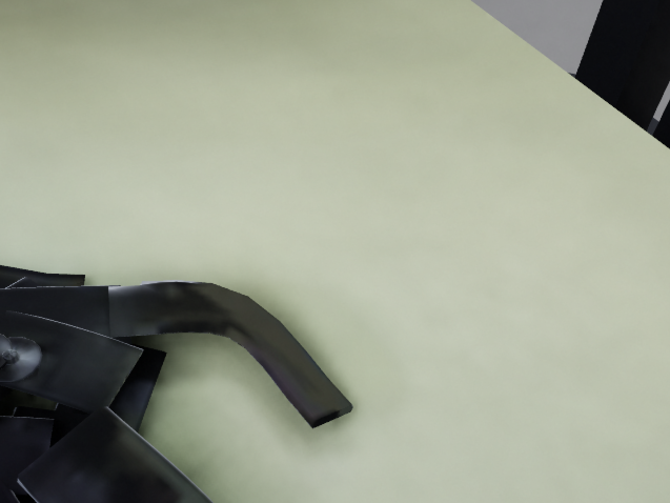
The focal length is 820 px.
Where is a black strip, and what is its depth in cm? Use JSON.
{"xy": [292, 380], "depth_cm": 13.3}
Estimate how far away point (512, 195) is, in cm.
18.0
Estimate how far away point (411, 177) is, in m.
0.18
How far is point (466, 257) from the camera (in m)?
0.16
